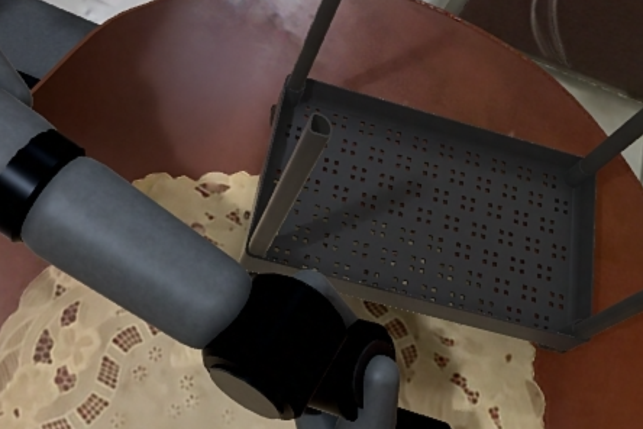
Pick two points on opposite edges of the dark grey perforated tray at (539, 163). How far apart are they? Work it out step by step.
Real span ≈ 28.9 cm
Opposite edges: (260, 169), (593, 253)
Apparent span = sqrt((593 - 260)^2 + (253 - 169)^2) = 343 px
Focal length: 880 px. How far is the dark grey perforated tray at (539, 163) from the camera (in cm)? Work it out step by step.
Depth = focal length * real span / apparent span = 880 * 28.9 / 343 = 74.1 cm
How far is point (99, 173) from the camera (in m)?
0.48
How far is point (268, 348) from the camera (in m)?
0.46
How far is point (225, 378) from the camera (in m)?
0.47
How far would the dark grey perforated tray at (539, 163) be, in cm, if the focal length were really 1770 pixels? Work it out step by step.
Depth = focal length * real span / apparent span = 1770 * 28.9 / 343 = 149.1 cm
